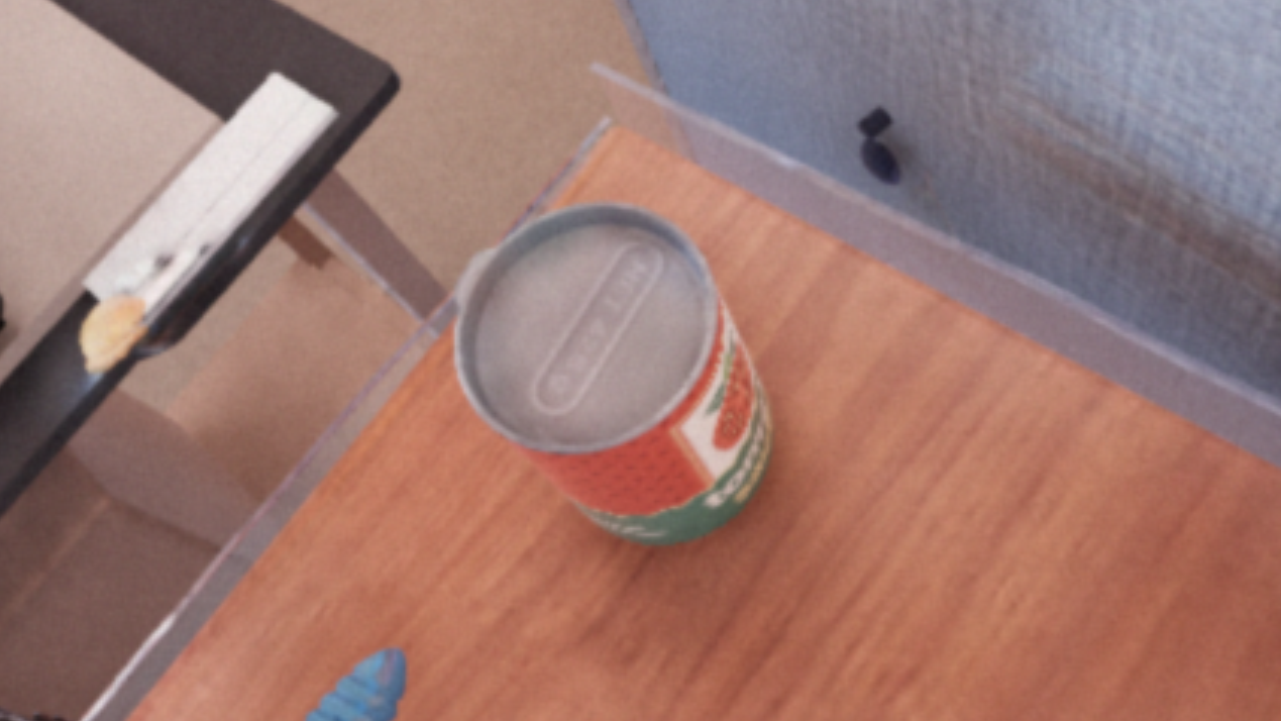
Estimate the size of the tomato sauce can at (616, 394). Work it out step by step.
Actual span ~ 9.9 cm
Edge pixels: (535, 218), (684, 542)
Apparent span = sqrt((684 - 535)**2 + (542 - 218)**2) = 357 px
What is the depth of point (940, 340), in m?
0.323
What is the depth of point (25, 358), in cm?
45.1
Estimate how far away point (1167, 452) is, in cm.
28.9
